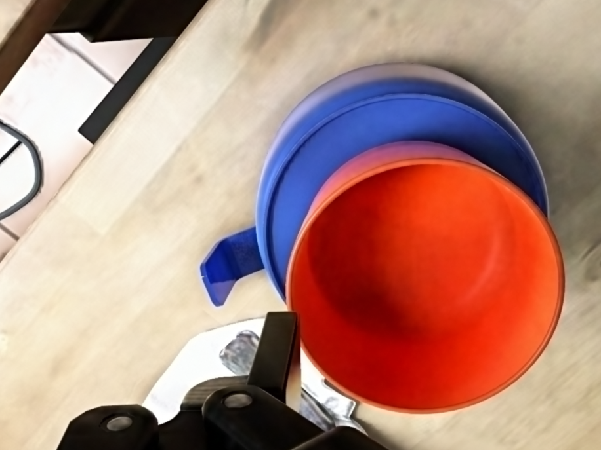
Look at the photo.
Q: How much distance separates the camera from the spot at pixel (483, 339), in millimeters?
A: 207 millimeters
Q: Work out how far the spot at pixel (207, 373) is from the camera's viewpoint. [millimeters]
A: 293 millimeters
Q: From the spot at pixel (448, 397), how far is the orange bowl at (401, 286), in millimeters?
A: 45 millimeters
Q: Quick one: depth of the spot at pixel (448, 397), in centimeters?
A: 19 centimeters
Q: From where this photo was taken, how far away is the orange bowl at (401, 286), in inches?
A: 9 inches
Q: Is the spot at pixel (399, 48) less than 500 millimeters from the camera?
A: yes
